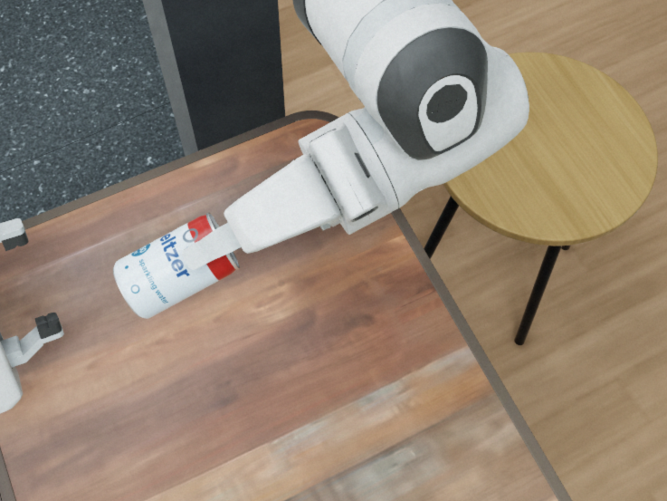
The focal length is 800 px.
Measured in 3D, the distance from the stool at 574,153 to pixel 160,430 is 75.8 cm.
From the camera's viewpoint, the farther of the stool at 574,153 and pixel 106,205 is the stool at 574,153.
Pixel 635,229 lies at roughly 164.9 cm from the camera.
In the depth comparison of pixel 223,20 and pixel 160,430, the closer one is pixel 160,430.
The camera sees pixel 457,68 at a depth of 53.9 cm.
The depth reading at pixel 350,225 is 62.4 cm.
